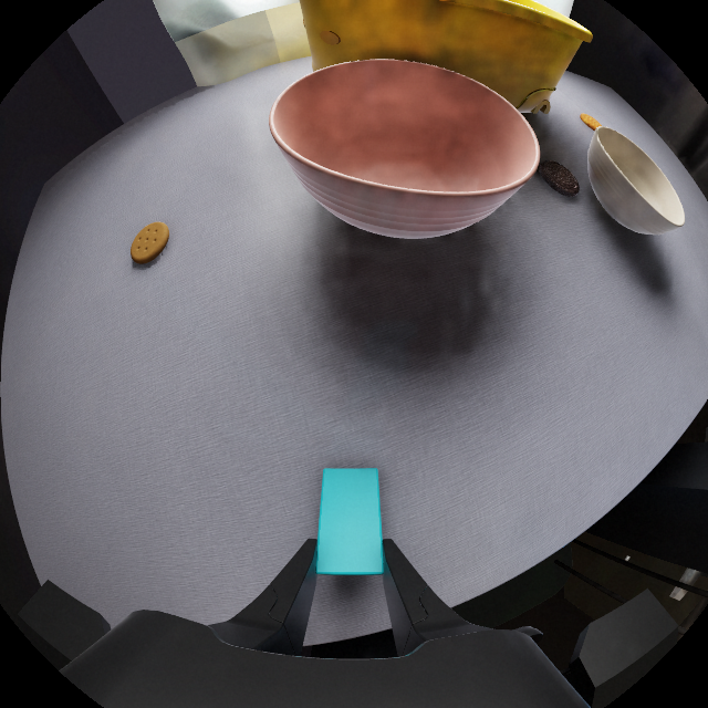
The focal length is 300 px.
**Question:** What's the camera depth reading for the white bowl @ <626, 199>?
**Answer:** 6 inches

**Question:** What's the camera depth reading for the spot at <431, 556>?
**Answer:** 5 inches

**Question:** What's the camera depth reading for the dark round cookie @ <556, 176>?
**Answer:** 8 inches

